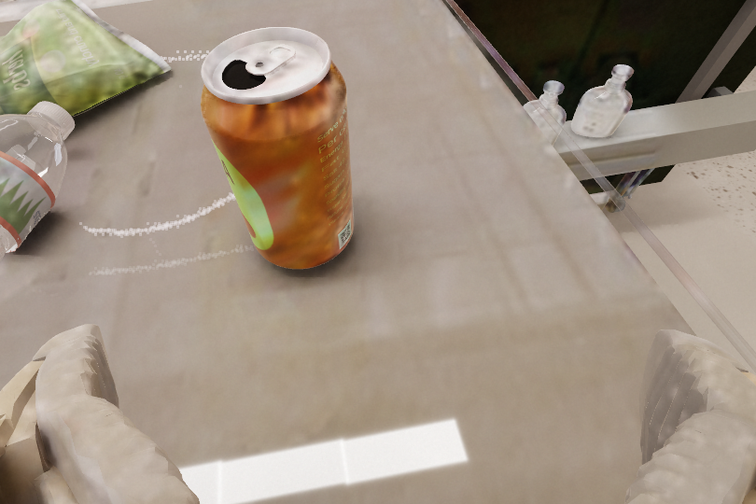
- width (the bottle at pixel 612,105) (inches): 3.5
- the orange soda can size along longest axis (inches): 4.9
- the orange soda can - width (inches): 2.4
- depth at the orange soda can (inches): 6.4
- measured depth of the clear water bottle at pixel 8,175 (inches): 9.8
